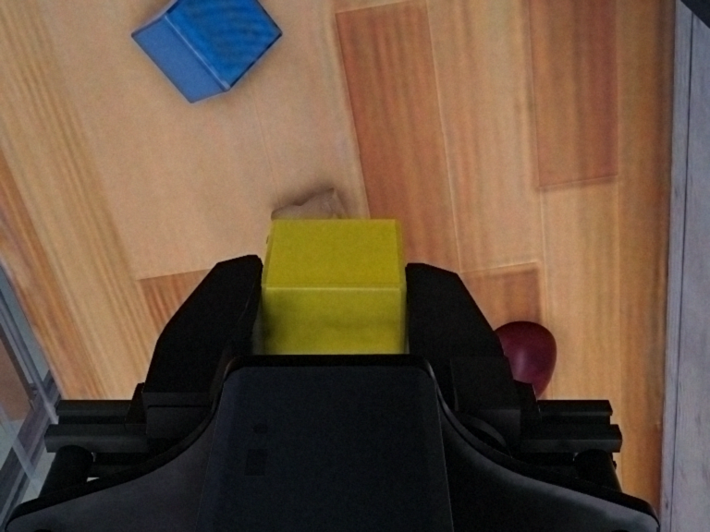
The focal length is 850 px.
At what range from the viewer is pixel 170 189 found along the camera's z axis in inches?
11.81

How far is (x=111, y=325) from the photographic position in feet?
1.083

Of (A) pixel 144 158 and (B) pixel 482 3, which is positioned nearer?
(B) pixel 482 3

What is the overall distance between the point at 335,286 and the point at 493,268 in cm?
15.9

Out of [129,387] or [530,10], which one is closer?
[530,10]

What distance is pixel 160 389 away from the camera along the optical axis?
13.9 cm

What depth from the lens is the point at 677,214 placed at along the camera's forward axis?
0.981 feet

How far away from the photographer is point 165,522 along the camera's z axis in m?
0.130

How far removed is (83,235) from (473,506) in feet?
0.724

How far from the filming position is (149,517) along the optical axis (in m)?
0.130

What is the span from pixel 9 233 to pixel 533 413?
8.97 inches

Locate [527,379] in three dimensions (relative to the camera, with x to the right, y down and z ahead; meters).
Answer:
(0.066, 0.044, 0.326)

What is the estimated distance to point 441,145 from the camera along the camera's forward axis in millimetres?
292

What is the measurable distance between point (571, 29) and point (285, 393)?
203 mm

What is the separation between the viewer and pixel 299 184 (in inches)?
11.79

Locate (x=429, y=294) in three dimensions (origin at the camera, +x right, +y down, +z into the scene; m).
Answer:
(0.015, 0.006, 0.171)

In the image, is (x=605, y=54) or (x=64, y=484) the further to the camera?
(x=605, y=54)

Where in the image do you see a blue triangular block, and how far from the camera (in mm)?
(201, 53), 254 mm
